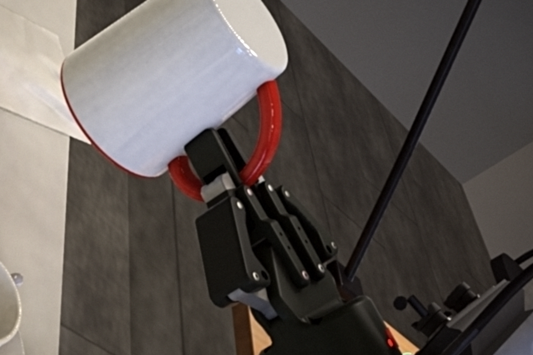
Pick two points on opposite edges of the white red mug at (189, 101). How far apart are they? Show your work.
Actual span ≈ 12.4 cm
Edges: (65, 101), (280, 101)
Span in pixels = 280 - 65 = 215 px
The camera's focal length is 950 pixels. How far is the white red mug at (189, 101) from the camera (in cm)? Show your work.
Depth = focal length × actual span / span in pixels = 950 × 12.4 / 215 = 54.8 cm
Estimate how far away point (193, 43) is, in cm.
51.9
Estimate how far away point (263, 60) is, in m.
0.53
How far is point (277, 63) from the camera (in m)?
0.54
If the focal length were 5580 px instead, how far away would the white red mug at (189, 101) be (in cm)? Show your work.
Depth = focal length × actual span / span in pixels = 5580 × 12.4 / 215 = 321.8 cm
